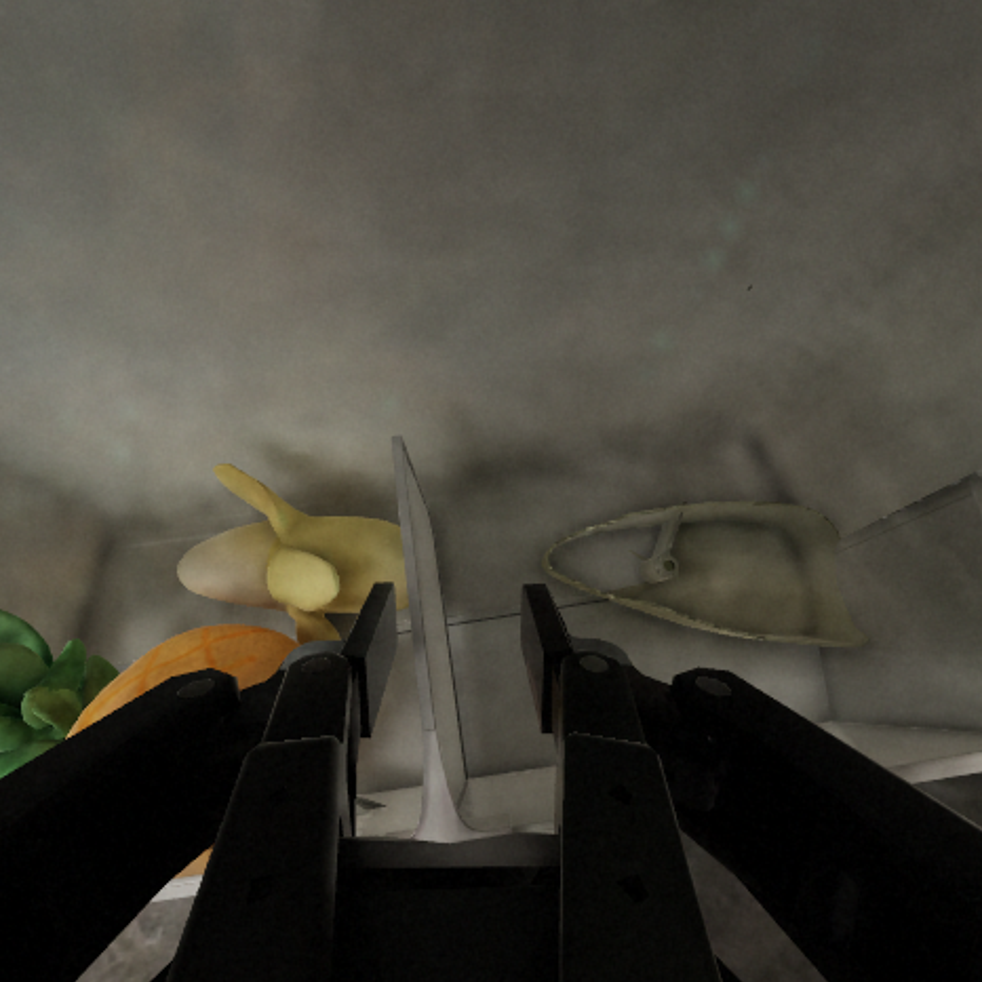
how far to strafe and how far to raise or lower to aim at the point at x=306, y=304 Answer: 5.5 cm to the left and 9.8 cm up
How deep is the hollow pointed oval shell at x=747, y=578 relative to the fingertips, in the gripper's pointing direction? Answer: 9.0 cm
What forward advance puts the fingertips level with the point at x=306, y=304? Answer: 4.3 cm
Determine whether the point at x=367, y=154 or the point at x=329, y=574 is closer to the gripper's fingertip. Answer: the point at x=329, y=574
